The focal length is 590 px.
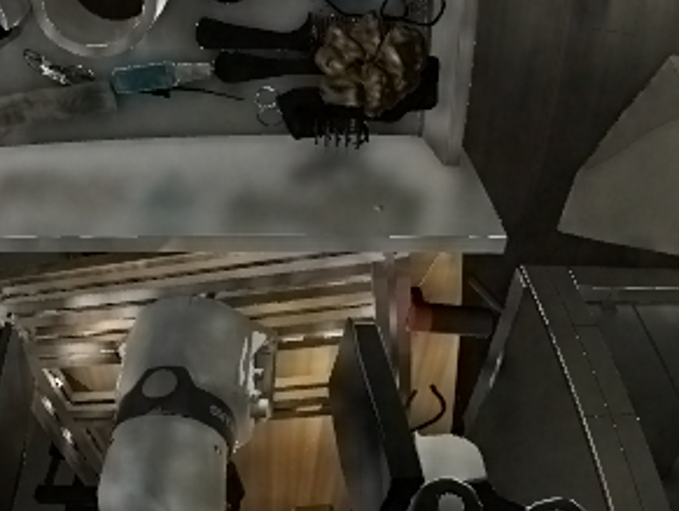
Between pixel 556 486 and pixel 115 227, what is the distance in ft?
3.948

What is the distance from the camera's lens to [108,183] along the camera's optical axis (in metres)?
0.556

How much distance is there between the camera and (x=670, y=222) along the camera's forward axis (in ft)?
5.073

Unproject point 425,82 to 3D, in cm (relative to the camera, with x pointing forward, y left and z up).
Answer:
(57.2, -9.1, 16.9)

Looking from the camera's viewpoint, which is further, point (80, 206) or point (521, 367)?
point (521, 367)

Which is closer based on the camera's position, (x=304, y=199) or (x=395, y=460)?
(x=395, y=460)

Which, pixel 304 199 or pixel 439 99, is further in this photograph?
pixel 439 99

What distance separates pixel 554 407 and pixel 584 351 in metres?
0.150

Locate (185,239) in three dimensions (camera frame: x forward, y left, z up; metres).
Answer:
(0.496, 0.132, 0.014)

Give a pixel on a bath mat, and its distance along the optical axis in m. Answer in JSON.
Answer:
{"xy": [675, 173], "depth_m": 1.448}

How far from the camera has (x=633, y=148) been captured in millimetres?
1394

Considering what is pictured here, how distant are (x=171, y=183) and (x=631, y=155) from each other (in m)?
1.270

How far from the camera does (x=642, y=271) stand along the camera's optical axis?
1638mm

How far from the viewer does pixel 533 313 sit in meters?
1.514

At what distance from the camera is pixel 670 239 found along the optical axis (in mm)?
1582

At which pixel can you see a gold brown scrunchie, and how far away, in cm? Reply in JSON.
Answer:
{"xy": [404, 50], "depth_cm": 54.4}

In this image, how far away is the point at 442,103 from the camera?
0.592 metres

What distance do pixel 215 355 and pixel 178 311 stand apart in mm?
63

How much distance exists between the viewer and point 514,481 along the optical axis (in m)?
1.527
